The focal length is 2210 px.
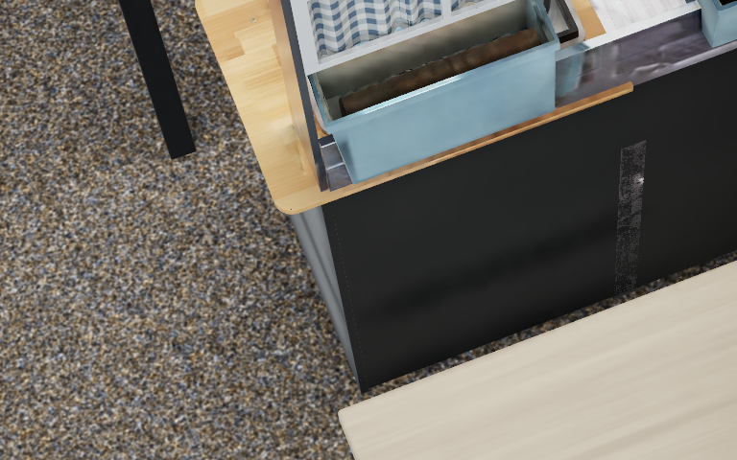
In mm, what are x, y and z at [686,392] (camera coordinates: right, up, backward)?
(276, -141, -1924)

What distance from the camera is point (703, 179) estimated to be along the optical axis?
2.527 m

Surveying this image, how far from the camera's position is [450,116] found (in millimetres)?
2137

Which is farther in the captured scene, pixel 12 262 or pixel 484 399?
pixel 12 262

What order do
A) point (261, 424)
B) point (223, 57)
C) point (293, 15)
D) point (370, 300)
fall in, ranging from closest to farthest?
point (293, 15)
point (223, 57)
point (370, 300)
point (261, 424)

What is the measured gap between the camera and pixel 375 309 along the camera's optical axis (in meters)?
2.506

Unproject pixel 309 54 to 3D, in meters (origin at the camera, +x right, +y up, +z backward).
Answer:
(-0.053, 0.159, -1.998)

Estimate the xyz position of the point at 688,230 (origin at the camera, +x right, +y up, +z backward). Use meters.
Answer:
(0.381, -0.001, -2.633)

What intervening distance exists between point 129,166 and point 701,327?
1.111m

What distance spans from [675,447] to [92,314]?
3.503 ft

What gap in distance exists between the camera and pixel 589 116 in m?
2.295

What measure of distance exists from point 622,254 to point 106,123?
72.1cm

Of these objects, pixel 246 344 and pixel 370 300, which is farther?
pixel 246 344

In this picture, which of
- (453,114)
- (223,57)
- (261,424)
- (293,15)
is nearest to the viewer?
(293,15)

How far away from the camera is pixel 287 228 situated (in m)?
2.808

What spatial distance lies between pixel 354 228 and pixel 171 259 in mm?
538

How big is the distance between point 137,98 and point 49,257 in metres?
0.251

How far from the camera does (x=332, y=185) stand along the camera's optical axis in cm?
221.6

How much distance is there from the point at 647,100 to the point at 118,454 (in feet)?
2.671

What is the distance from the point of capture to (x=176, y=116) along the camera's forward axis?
2.777 meters

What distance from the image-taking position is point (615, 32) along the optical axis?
2.171 meters

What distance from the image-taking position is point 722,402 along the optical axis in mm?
1917

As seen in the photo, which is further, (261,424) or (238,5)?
(261,424)
